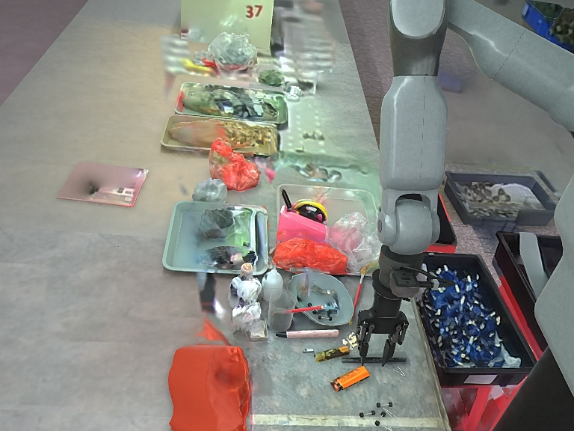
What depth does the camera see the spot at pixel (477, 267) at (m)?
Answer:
Approx. 1.72 meters
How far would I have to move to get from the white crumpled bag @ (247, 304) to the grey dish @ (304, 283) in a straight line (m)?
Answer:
Approx. 0.19 meters
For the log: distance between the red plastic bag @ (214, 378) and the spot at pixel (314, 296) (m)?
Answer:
Approx. 0.34 meters
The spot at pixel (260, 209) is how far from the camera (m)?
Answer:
Approx. 1.43 meters
